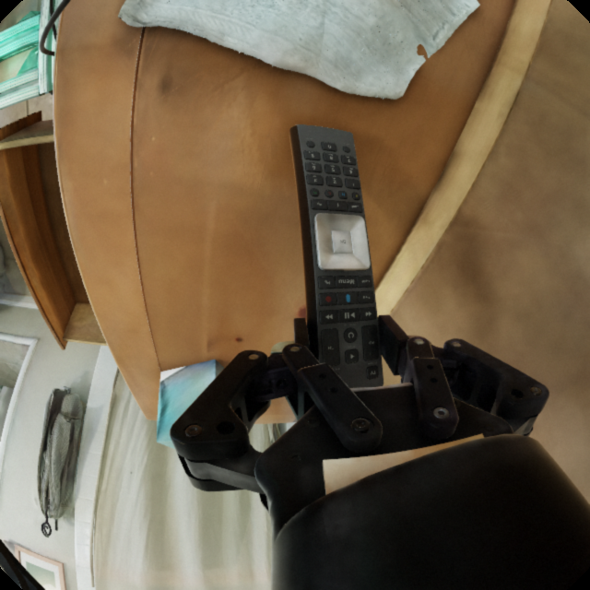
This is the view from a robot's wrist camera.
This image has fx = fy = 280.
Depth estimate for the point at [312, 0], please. 11.1cm
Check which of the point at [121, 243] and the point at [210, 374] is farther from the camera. the point at [210, 374]
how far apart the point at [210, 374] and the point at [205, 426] 35.5cm
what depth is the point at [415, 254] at 28.5cm
